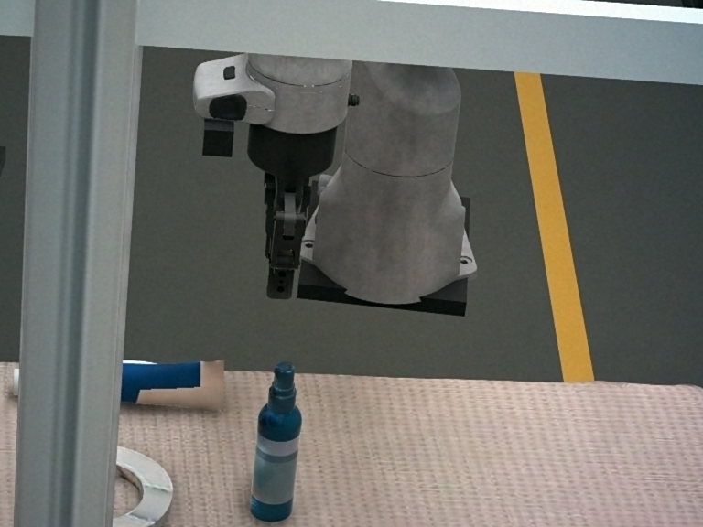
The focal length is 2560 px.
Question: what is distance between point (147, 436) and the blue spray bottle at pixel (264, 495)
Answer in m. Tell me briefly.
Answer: Somewhere around 0.16 m.

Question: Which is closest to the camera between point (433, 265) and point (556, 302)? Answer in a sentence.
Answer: Point (433, 265) is closer to the camera.

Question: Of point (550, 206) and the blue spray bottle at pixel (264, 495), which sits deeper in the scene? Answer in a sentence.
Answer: That would be point (550, 206).

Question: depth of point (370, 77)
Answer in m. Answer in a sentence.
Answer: The camera is 2.46 m from point (370, 77).

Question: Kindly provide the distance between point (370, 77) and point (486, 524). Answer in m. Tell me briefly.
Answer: Approximately 0.45 m.

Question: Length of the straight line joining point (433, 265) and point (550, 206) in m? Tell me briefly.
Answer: ~1.52 m

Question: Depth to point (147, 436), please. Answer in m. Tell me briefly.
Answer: Estimated at 2.36 m.

